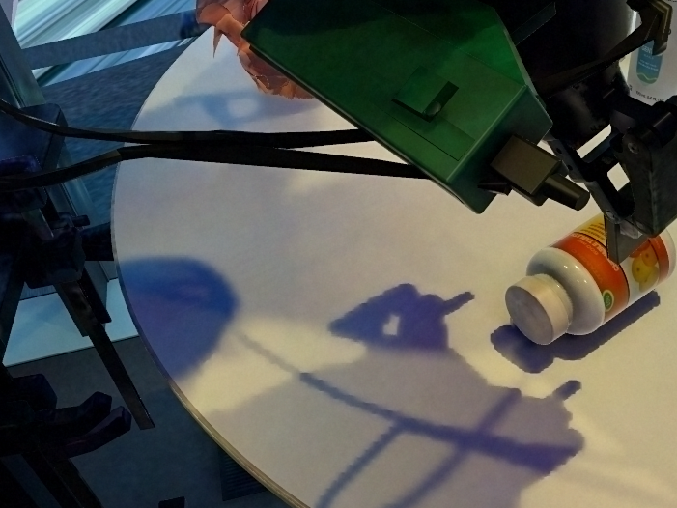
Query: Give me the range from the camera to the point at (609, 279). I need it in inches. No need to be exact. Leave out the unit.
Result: 17
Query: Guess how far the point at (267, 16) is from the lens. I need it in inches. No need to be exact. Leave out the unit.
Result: 12
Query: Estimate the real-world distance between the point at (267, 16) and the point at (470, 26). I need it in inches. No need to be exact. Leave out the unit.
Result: 4
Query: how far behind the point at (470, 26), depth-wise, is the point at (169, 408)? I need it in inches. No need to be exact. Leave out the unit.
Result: 61
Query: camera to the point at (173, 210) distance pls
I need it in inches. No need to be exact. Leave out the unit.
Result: 24
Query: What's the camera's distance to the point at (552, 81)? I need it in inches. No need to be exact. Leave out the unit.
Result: 10
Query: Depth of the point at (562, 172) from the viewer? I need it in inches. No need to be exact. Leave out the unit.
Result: 9
